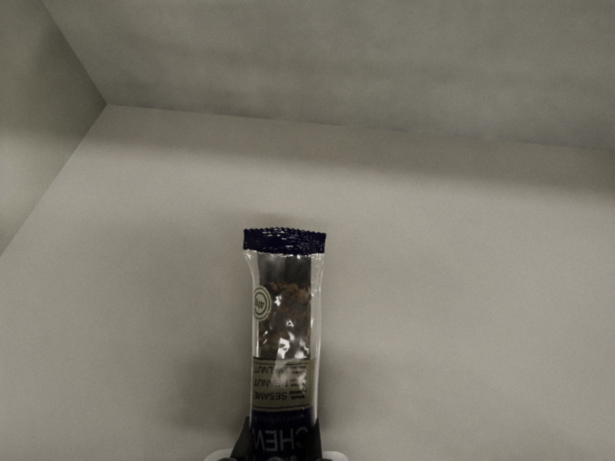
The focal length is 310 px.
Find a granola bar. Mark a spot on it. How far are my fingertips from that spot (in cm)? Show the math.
Where the fingertips would meet: at (283, 434), depth ≈ 16.8 cm
Granola bar: at (279, 400), depth ≈ 15.2 cm
Ahead = object depth - fingertip depth = 15.2 - 16.8 = -1.6 cm
Right of the fingertips ≈ 0.0 cm
Down from the fingertips ≈ -2.7 cm
Distance = √(ahead² + right² + down²) = √((-1.6)² + 0.0² + (-2.7)²) = 3.1 cm
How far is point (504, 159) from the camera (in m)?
0.293
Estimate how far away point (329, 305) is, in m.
0.220
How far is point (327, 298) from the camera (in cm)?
22.3
